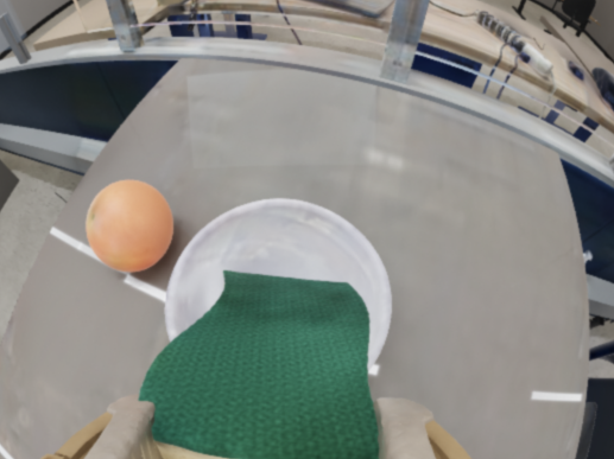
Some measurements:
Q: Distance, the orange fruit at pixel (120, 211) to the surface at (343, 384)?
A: Approx. 18.0 centimeters
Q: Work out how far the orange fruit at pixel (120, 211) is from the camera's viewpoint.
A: Approx. 17.9 centimeters
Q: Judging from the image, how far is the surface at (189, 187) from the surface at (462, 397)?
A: Approx. 31.0 centimeters
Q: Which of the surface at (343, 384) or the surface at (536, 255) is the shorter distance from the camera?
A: The surface at (343, 384)
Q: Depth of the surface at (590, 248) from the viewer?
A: Approx. 62.3 centimeters
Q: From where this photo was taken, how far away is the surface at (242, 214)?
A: Approx. 18.4 centimeters
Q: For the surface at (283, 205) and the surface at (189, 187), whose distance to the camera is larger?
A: The surface at (189, 187)
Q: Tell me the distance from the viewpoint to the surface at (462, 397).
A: Approx. 19.5 centimeters
